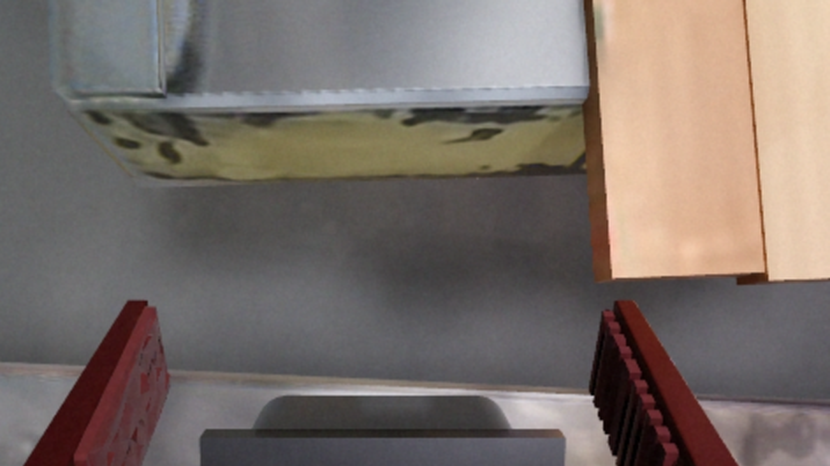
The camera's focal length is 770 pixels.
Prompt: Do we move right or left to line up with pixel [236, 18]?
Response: For pixel [236, 18], it's left.

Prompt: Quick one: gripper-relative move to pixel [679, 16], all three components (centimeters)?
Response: That's 9.2 cm right, 4.2 cm up and 11.5 cm forward.

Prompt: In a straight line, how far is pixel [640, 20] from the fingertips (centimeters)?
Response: approx 14.5 cm

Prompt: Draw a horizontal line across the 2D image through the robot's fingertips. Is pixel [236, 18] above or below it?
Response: In the 2D image, pixel [236, 18] is above the robot's fingertips.

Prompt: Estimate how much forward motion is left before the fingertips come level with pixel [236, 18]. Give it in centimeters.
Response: Approx. 11.6 cm.

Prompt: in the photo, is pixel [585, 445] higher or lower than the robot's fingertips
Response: Pixel [585, 445] is lower in the photo.

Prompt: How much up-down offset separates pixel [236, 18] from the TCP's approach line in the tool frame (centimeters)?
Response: It's 4.1 cm up.

